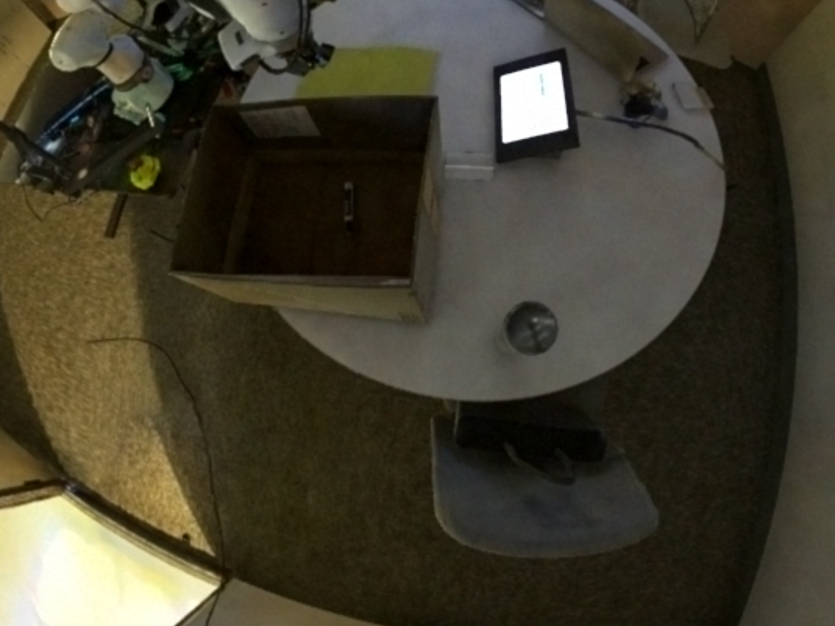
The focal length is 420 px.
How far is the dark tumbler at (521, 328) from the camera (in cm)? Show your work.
True size ~ 9.2 cm
Opposite edges: (499, 328), (558, 328)
Size in pixels = 558 - 499 = 59 px
Depth = focal length * true size / size in pixels = 420 * 9.2 / 59 = 65.5 cm
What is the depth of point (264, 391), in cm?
150.2
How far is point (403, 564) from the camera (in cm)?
141.3
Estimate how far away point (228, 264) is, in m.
0.802
